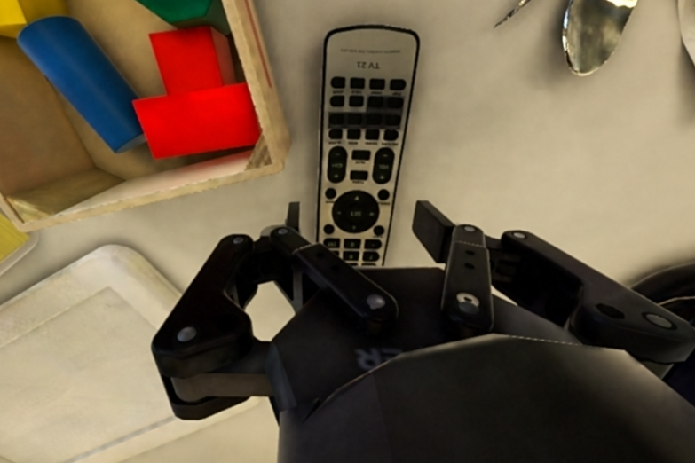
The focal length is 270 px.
distance from the silverware spoon near (585, 42) to the blue cylinder near (58, 44) (cm): 26.9
closer to viewer the red cube near (185, 59) vs the white bin lid near (40, 370): red cube
longest extent of the red cube near (185, 59) (cm): 3.8
larger camera distance the silverware spoon or the blue cylinder: silverware spoon
